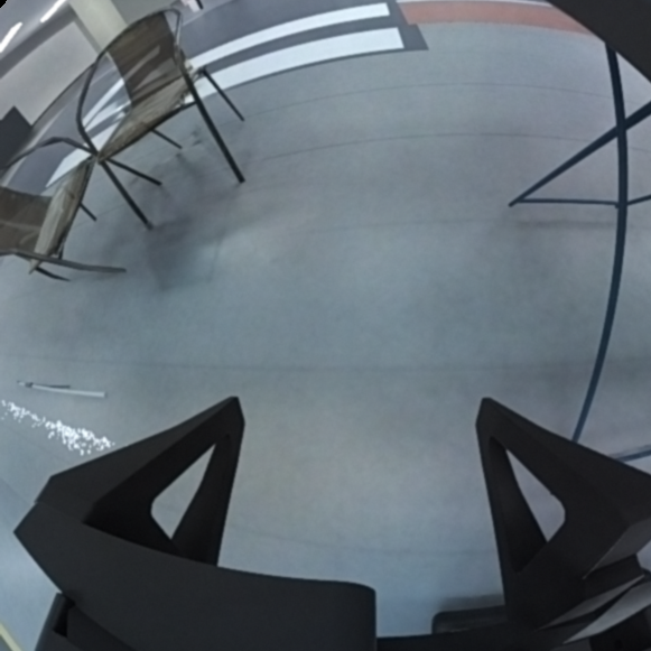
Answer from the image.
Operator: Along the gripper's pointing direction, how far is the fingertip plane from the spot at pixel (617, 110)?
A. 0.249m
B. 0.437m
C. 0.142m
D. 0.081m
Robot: A.
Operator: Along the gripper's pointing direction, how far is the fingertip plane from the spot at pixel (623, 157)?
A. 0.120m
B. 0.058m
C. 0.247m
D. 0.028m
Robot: C.
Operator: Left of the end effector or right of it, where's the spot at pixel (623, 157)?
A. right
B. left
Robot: A.
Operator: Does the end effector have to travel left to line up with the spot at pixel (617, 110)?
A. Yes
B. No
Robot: B.
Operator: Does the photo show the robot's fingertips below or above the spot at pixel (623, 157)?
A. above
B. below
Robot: B.
